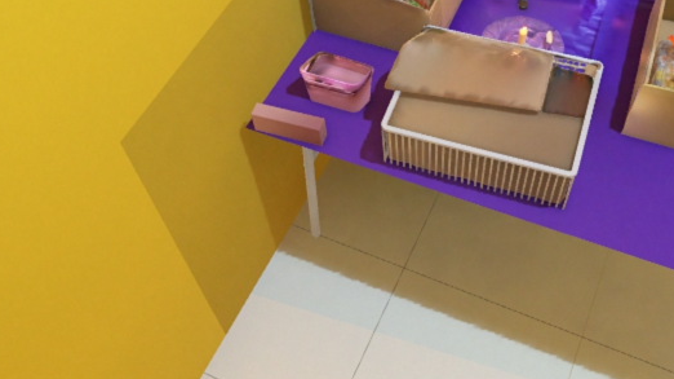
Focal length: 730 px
The range from the camera to the pink basket seen at <323, 84> is one hundred sixty-four centimetres.
The camera is separated from the white plastic basket seen at <532, 128> by one hundred forty-seven centimetres.
From the viewpoint of this photo, pixel <510, 88> is one hundred fifty centimetres away.
The camera sees pixel <590, 70> at a depth of one hundred fifty-five centimetres.
